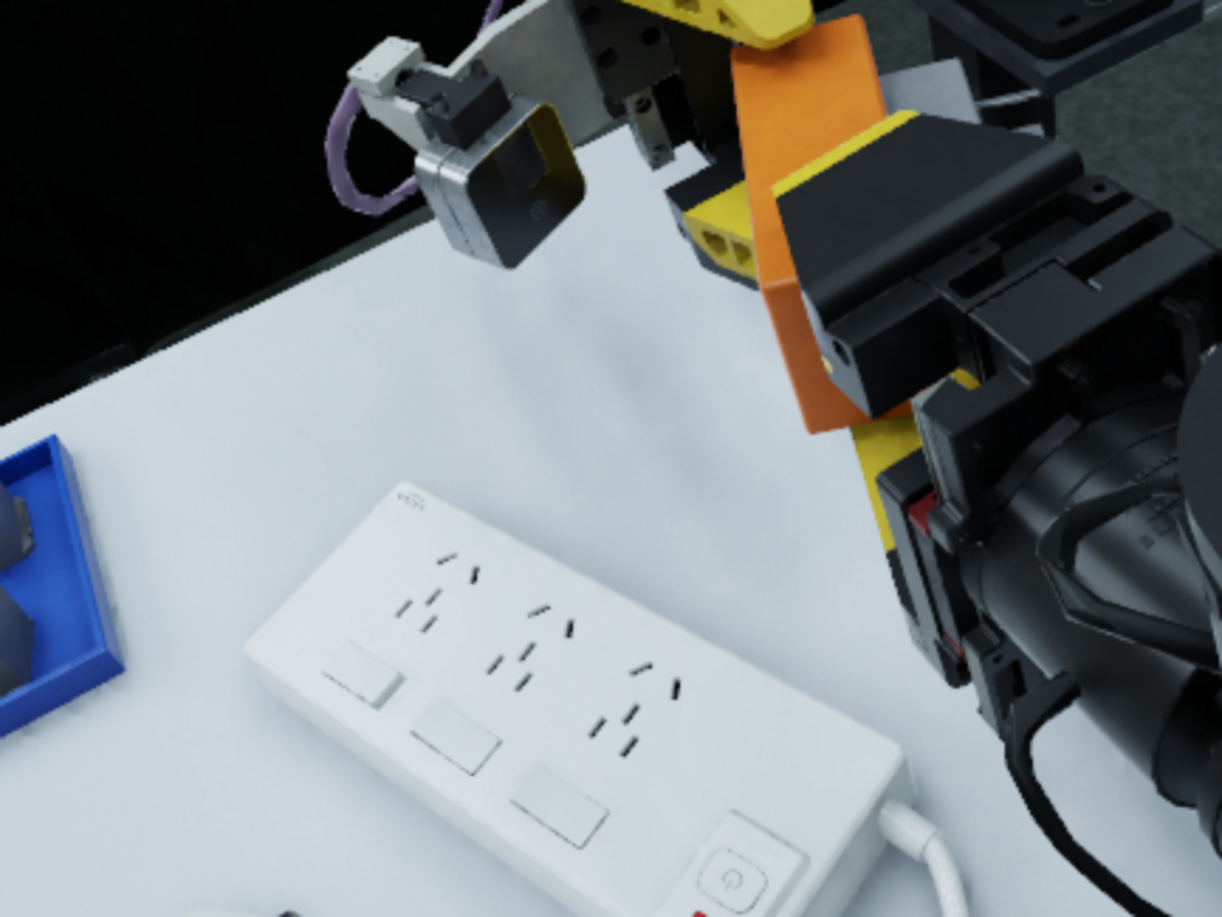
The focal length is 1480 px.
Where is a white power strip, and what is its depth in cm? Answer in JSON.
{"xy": [503, 678], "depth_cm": 47.5}
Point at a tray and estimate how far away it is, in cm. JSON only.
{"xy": [55, 509], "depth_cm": 62.3}
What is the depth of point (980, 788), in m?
0.43
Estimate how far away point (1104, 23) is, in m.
0.64
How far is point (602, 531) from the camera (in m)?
0.54
